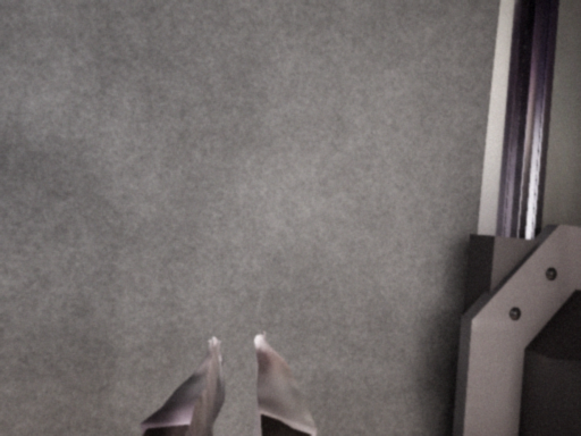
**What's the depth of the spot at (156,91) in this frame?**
About 9.5 inches.

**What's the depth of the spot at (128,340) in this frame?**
About 9.4 inches.

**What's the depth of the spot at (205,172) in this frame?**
About 9.8 inches.

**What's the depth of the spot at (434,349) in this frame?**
About 11.6 inches.

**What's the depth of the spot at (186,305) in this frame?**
About 9.8 inches.

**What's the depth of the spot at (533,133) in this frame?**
About 11.9 inches.

